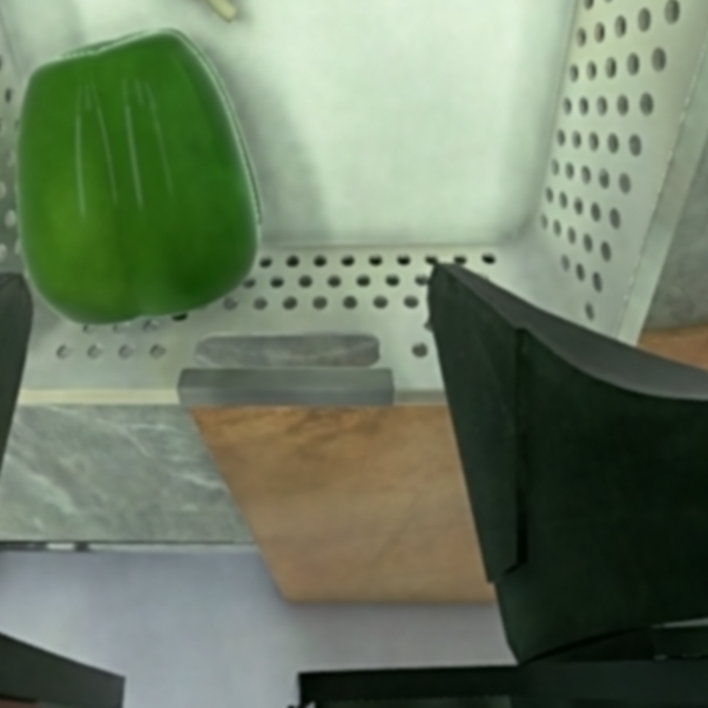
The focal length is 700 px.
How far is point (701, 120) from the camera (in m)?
0.162
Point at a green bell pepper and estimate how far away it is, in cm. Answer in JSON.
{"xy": [140, 147], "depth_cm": 19.5}
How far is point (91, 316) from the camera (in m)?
0.219
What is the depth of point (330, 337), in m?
0.319
